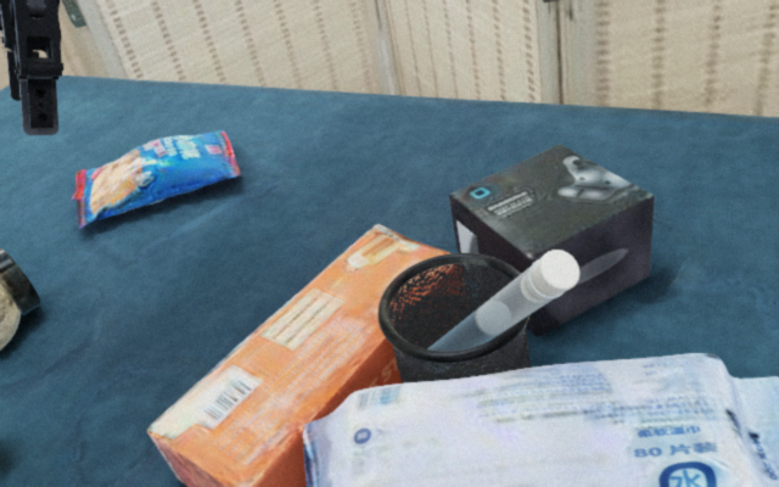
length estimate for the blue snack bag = 17.6 centimetres
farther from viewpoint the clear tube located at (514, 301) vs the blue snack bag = the blue snack bag
